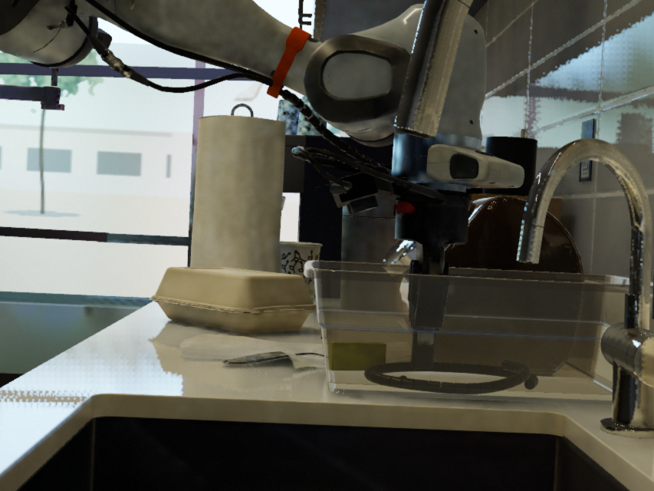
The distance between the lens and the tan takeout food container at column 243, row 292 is 137.4cm.
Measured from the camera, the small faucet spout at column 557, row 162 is 75.2cm away.
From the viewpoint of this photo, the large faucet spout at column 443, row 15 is 62.2cm away.
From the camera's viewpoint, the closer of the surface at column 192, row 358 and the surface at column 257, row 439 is the surface at column 257, row 439.
